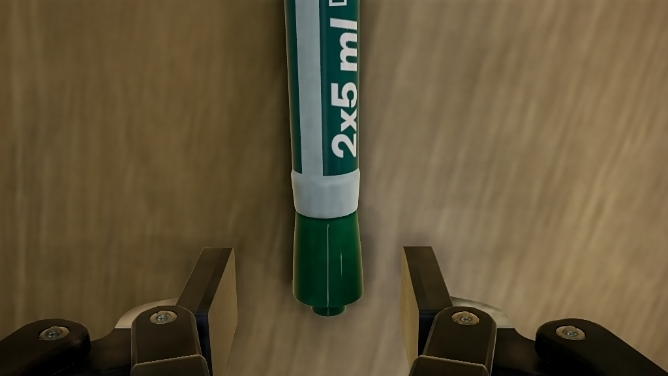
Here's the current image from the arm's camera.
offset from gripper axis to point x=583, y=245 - Right: 72 millimetres; up: 7 millimetres
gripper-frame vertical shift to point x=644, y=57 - Up: 57 millimetres
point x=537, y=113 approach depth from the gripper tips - 8 millimetres
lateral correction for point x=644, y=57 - Right
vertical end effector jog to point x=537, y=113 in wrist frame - Up: 43 millimetres
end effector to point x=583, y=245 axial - 8 millimetres
